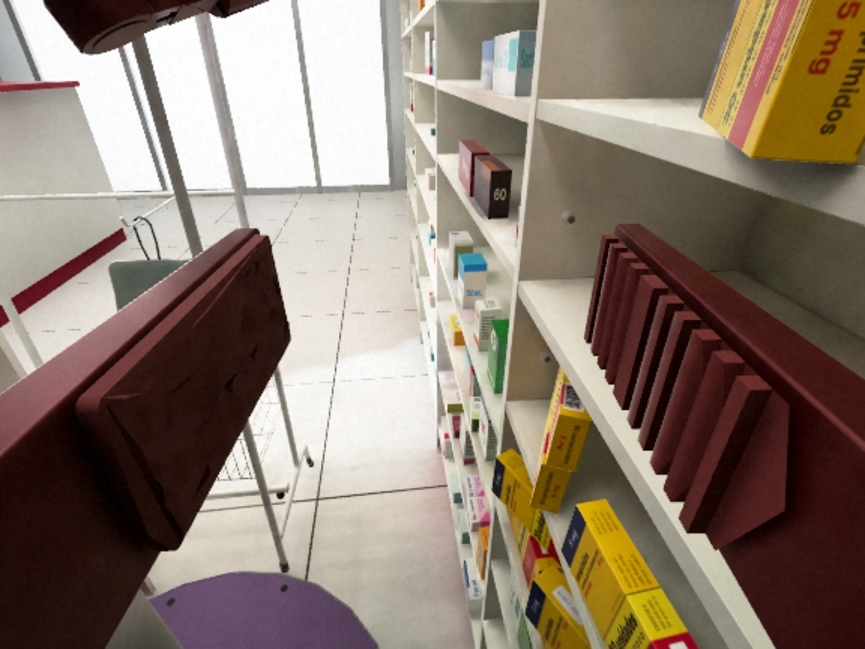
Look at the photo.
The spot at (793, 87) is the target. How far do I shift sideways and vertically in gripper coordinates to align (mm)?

right 84 mm, up 30 mm

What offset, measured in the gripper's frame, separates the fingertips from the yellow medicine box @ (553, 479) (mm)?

right 87 mm, down 238 mm, forward 157 mm

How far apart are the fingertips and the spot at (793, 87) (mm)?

about 101 mm

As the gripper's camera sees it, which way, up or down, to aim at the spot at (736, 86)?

up

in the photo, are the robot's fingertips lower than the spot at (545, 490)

no

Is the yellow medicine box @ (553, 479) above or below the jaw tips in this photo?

below

